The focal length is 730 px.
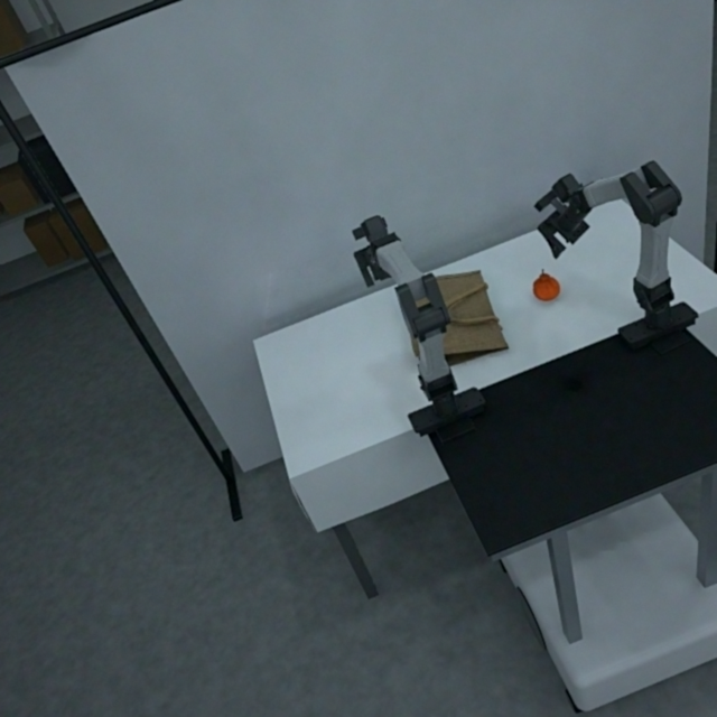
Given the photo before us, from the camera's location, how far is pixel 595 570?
6.970 ft

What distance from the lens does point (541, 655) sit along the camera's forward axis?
2.239 m

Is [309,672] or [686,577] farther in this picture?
[309,672]

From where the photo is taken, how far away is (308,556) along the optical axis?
2.738 metres

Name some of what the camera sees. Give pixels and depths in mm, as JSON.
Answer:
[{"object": "orange fruit", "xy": [541, 287], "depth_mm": 2252}]

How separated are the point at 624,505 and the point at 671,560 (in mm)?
568

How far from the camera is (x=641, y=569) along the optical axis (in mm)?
2090

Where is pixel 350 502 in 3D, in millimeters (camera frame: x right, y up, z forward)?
(-25, -423, 2155)

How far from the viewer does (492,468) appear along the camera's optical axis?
178.1 centimetres

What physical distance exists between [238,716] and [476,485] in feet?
4.053

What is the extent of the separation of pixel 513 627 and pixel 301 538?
2.859 ft

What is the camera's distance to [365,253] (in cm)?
194.6

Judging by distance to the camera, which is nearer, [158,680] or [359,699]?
[359,699]

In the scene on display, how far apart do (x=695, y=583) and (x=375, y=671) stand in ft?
3.296

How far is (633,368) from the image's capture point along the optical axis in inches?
74.55

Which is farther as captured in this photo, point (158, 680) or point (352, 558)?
point (158, 680)

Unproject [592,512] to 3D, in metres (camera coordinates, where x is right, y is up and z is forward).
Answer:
(0.517, -0.341, 1.623)

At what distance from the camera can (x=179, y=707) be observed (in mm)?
2435
